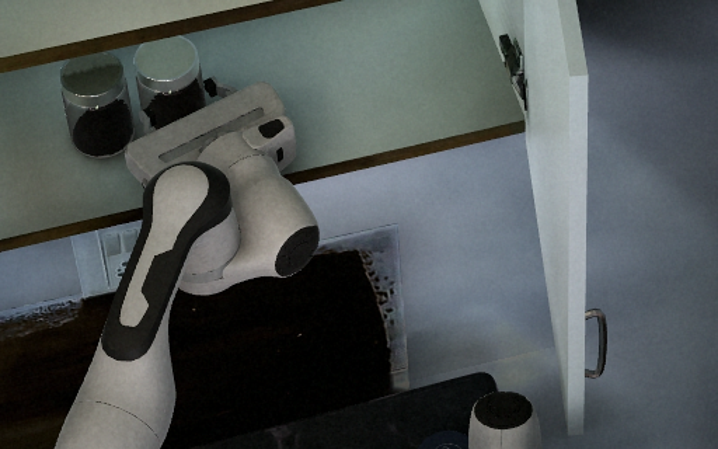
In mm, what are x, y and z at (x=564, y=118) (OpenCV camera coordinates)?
(206, -106, 2747)

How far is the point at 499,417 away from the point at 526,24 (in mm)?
463

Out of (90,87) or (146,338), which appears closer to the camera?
(146,338)

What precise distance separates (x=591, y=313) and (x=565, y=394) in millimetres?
118

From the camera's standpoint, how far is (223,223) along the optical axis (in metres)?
3.12

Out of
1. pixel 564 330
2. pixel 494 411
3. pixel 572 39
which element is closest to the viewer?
pixel 572 39

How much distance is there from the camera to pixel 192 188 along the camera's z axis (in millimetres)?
3097

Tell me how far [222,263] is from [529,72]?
1.392 feet

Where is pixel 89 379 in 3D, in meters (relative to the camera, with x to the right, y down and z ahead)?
(-0.302, 0.173, 3.058)

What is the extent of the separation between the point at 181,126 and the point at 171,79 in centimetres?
5.9

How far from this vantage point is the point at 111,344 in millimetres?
3038

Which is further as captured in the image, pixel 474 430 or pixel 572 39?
pixel 474 430

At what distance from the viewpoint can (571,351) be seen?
2.98 meters

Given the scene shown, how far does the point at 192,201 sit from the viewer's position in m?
3.09

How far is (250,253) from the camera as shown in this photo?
3172mm

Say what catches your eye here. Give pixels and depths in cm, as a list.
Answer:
- black pepper jar (108, 138): 333.6 cm

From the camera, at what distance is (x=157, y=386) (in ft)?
10.00

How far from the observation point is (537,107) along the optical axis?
10.234 feet
